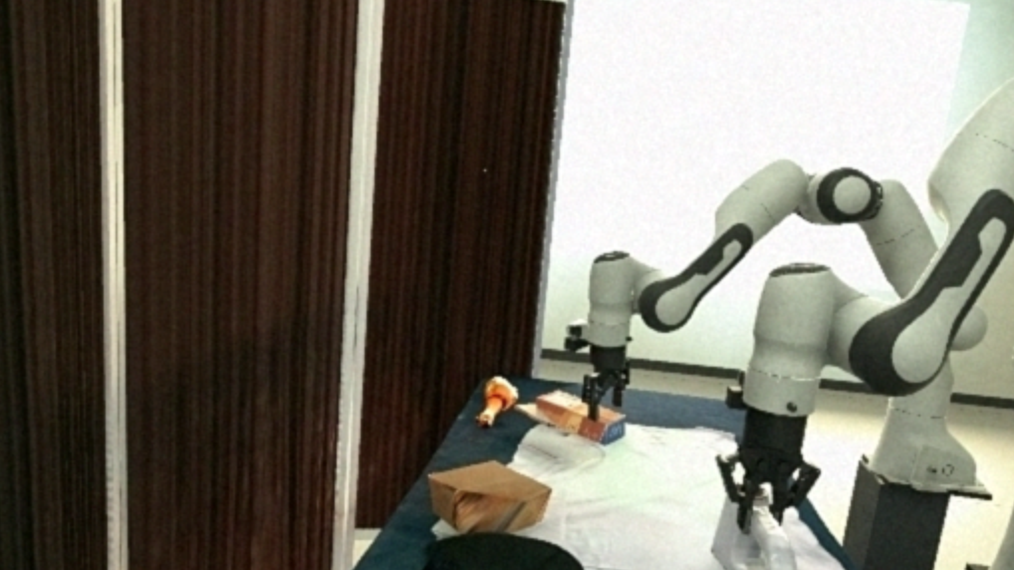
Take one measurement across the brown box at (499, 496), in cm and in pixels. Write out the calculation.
True size ≈ 17.7 cm
Opposite edges: (432, 499), (551, 494)
Size in the image = √((551 − 432)² + (499 − 494)²) = 119 px
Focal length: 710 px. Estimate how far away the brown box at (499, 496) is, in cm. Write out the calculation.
Depth = focal length × true size ÷ size in the image = 710 × 17.7 ÷ 119 = 105.6 cm
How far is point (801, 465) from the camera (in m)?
0.905
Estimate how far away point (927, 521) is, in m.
1.441
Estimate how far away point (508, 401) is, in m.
1.601
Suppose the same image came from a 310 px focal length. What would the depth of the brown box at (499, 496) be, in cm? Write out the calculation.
Depth = focal length × true size ÷ size in the image = 310 × 17.7 ÷ 119 = 46.1 cm
